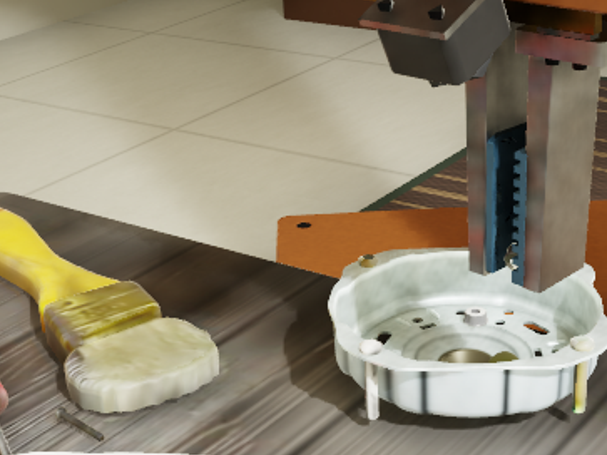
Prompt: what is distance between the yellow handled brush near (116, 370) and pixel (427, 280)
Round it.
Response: 12 centimetres

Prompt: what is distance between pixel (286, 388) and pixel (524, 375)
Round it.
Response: 9 centimetres

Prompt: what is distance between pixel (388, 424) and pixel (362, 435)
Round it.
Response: 1 centimetre

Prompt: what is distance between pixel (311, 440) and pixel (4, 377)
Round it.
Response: 12 centimetres

